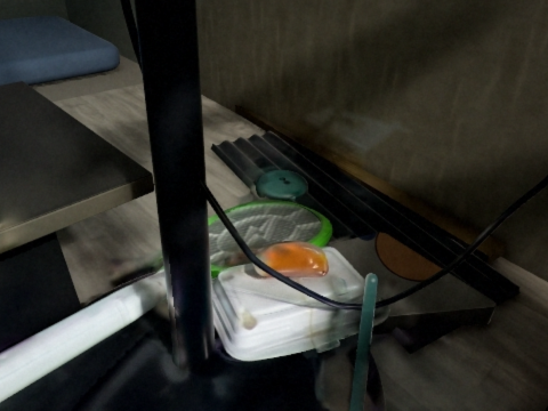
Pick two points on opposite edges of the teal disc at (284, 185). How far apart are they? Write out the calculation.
Physical size: about 9.3 cm
Endpoints: (255, 185), (307, 185)
Apparent size = 307 - 255 = 52 px
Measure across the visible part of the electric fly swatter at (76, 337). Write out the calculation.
Physical size: about 4.0 cm
Endpoints: (66, 317), (84, 351)
Apparent size = sqrt((84 - 66)^2 + (351 - 317)^2) = 38 px
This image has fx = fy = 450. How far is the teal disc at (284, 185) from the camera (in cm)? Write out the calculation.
Depth = focal length * physical size / apparent size = 450 * 9.3 / 52 = 80.5 cm
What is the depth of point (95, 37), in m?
1.393
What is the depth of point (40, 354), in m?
0.416
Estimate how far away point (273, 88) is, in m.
0.977
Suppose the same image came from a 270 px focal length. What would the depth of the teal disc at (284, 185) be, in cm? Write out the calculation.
Depth = focal length * physical size / apparent size = 270 * 9.3 / 52 = 48.3 cm
